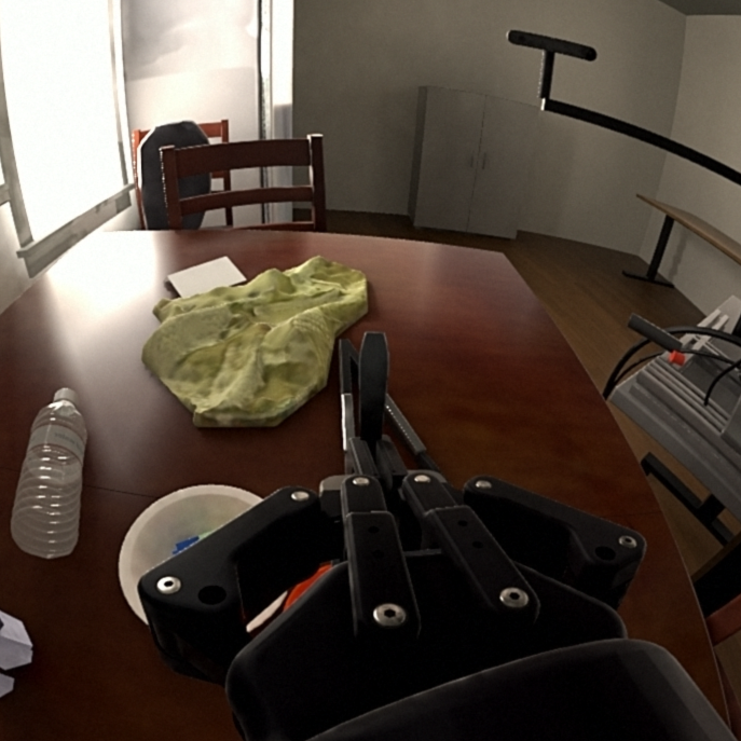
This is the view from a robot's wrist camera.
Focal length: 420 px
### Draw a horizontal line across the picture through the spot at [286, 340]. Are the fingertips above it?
No.

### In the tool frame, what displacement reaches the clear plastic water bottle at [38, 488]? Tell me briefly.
Move 24.8 cm left, 8.9 cm down and 11.5 cm forward.

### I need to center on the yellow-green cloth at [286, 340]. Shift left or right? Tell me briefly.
I'm going with left.

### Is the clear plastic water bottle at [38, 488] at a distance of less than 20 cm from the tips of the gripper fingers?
No

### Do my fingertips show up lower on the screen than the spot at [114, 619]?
No.

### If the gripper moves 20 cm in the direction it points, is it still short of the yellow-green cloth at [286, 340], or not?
Yes

